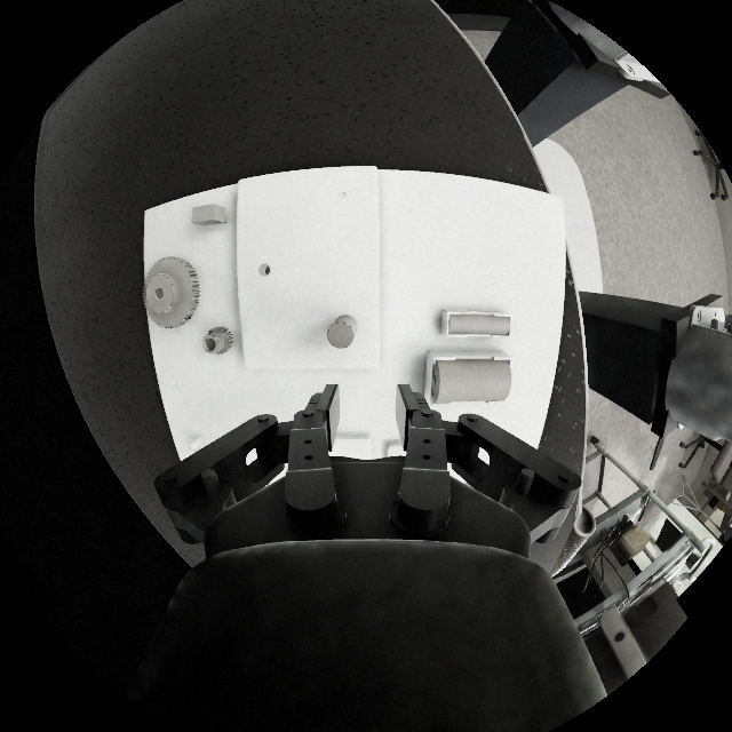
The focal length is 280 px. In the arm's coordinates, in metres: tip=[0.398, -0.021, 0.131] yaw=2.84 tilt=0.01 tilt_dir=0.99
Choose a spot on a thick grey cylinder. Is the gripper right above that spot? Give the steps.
Thick grey cylinder: at (471, 374)
Spot straight below the gripper: (367, 367)
Error right in the image: about 0.074 m
Error up in the image: about 0.004 m
Image right, in the arm's axes = (cos(yaw), sin(yaw)) = (cos(2.84), sin(2.84)) = (-0.955, 0.297)
Image up, in the arm's axes = (-sin(yaw), cos(yaw)) = (-0.297, -0.955)
Move = error right * image right + error up * image up = 0.074 * (-0.955, 0.297) + 0.004 * (-0.297, -0.955) = (-0.072, 0.018) m
Target = tip + move = (0.398, -0.021) + (-0.072, 0.018) = (0.326, -0.003) m
Length of the move = sqrt((-0.072)^2 + 0.018^2) = 0.074 m
Lined up (within 0.02 m)? 0.074 >= 0.02, so no
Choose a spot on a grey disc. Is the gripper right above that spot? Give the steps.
Grey disc: at (175, 283)
Spot straight below the gripper: (367, 367)
Error right in the image: about -0.156 m
Error up in the image: about 0.077 m
Image right, in the arm's axes = (cos(yaw), sin(yaw)) = (cos(2.84), sin(2.84)) = (-0.955, 0.297)
Image up, in the arm's axes = (-sin(yaw), cos(yaw)) = (-0.297, -0.955)
Move = error right * image right + error up * image up = -0.156 * (-0.955, 0.297) + 0.077 * (-0.297, -0.955) = (0.126, -0.120) m
Target = tip + move = (0.398, -0.021) + (0.126, -0.120) = (0.524, -0.141) m
Length of the move = sqrt(0.126^2 + (-0.120)^2) = 0.174 m
Lined up (within 0.02 m)? 0.174 >= 0.02, so no
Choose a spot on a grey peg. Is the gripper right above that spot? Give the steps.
Grey peg: at (340, 334)
Spot straight below the gripper: (367, 367)
Error right in the image: about -0.016 m
Error up in the image: about 0.036 m
Image right, in the arm's axes = (cos(yaw), sin(yaw)) = (cos(2.84), sin(2.84)) = (-0.955, 0.297)
Image up, in the arm's axes = (-sin(yaw), cos(yaw)) = (-0.297, -0.955)
Move = error right * image right + error up * image up = -0.016 * (-0.955, 0.297) + 0.036 * (-0.297, -0.955) = (0.005, -0.039) m
Target = tip + move = (0.398, -0.021) + (0.005, -0.039) = (0.403, -0.060) m
Length of the move = sqrt(0.005^2 + (-0.039)^2) = 0.039 m
Lined up (within 0.02 m)? 0.039 >= 0.02, so no
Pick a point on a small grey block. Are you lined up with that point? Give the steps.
Small grey block: at (215, 216)
Spot straight below the gripper: (367, 367)
Error right in the image: about -0.110 m
Error up in the image: about 0.123 m
Image right, in the arm's axes = (cos(yaw), sin(yaw)) = (cos(2.84), sin(2.84)) = (-0.955, 0.297)
Image up, in the arm's axes = (-sin(yaw), cos(yaw)) = (-0.297, -0.955)
Move = error right * image right + error up * image up = -0.110 * (-0.955, 0.297) + 0.123 * (-0.297, -0.955) = (0.069, -0.150) m
Target = tip + move = (0.398, -0.021) + (0.069, -0.150) = (0.467, -0.171) m
Length of the move = sqrt(0.069^2 + (-0.150)^2) = 0.165 m
Lined up (within 0.02 m)? 0.165 >= 0.02, so no
